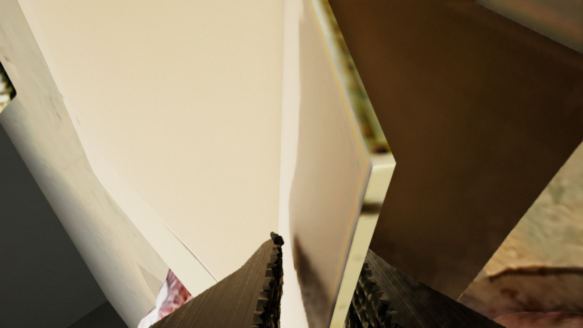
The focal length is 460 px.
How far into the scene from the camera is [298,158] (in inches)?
4.63

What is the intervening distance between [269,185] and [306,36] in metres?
0.091

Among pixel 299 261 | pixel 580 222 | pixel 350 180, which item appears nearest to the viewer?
pixel 350 180

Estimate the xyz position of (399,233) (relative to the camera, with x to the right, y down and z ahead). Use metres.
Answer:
(0.031, 0.020, 0.132)

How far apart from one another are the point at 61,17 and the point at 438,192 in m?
0.263

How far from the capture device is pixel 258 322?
8.0 centimetres

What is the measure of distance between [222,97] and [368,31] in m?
0.079

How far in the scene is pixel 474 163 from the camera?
0.324 feet

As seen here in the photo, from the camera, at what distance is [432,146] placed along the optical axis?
0.106 metres

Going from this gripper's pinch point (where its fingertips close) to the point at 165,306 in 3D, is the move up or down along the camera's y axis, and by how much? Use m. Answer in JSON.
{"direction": "down", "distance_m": 0.315}

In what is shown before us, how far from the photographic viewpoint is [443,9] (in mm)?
86

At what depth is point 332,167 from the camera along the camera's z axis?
80mm

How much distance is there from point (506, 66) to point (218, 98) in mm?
111

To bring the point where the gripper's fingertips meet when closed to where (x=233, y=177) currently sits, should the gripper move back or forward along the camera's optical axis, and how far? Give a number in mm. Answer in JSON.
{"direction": "forward", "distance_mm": 50}

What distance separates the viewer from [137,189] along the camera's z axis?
0.356 m

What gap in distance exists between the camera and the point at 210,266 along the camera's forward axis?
309 mm

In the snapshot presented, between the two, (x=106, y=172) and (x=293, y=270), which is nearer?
(x=293, y=270)

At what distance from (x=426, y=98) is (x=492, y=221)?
1.24 inches

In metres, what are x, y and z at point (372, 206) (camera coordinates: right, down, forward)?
(0.011, 0.006, 0.065)

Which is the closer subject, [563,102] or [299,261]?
[563,102]

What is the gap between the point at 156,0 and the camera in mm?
170

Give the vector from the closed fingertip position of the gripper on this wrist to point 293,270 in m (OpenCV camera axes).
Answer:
(-0.006, 0.007, 0.004)

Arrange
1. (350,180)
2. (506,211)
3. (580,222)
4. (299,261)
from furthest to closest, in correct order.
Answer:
1. (580,222)
2. (299,261)
3. (506,211)
4. (350,180)

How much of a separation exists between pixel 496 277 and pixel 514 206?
18.03 inches

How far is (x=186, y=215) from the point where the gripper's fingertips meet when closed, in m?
0.159

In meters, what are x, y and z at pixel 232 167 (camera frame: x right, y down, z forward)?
(-0.025, 0.002, 0.195)

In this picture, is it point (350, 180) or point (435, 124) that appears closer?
point (350, 180)
